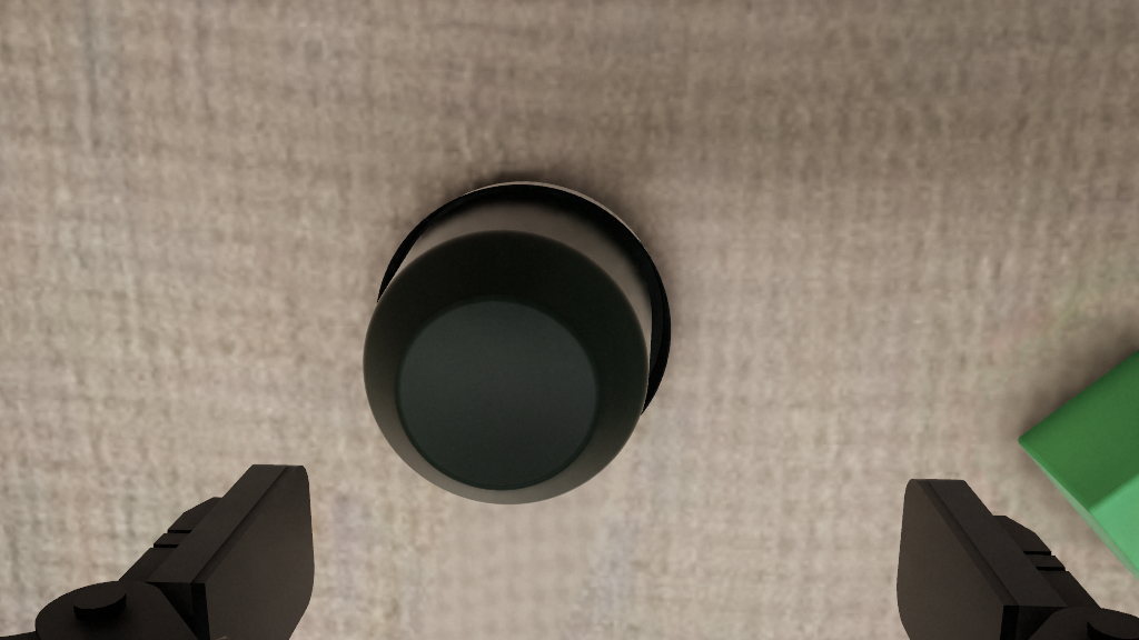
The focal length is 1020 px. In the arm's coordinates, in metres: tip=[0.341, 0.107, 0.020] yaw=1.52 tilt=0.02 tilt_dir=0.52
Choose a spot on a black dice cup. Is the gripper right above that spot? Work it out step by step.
Black dice cup: pixel (468, 340)
Where the gripper would land: (605, 350)
Error right in the image ≈ -0.030 m
Error up in the image ≈ 0.003 m
Image right, in the arm's axes = (cos(yaw), sin(yaw)) = (cos(1.52), sin(1.52)) = (0.051, 0.999)
Image up, in the arm's axes = (-sin(yaw), cos(yaw)) = (-0.999, 0.051)
Move = error right × image right + error up × image up = -0.030 × (0.051, 0.999) + 0.003 × (-0.999, 0.051) = (-0.005, -0.030) m
Target = tip + move = (0.341, 0.107) + (-0.005, -0.030) = (0.336, 0.077) m
Length of the move = √((-0.005)² + (-0.030)²) = 0.030 m
Lined up (within 0.02 m)? 0.030 ≥ 0.02, so no
